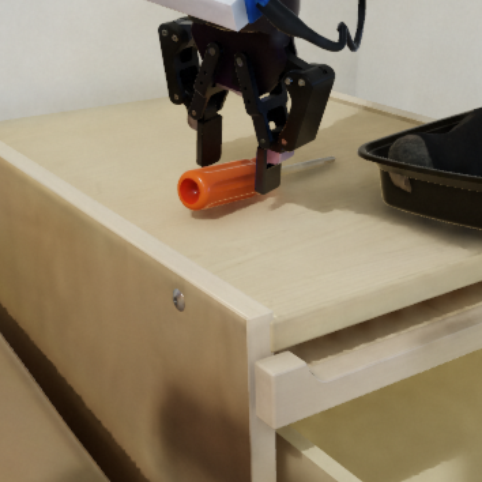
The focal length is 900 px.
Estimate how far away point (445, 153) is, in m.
0.638
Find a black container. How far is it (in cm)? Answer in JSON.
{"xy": [477, 204], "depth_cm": 60.1}
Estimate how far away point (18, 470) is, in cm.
43.3
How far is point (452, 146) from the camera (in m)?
0.641
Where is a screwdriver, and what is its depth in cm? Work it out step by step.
Position in the image: (198, 181)
Opposite edges: (214, 164), (222, 203)
Span in pixels = √((222 - 214)² + (203 - 164)²) = 40 px
Actual span ≈ 2.9 cm
Depth = focal length · actual span / span in pixels = 900 · 2.9 / 40 = 65.2 cm
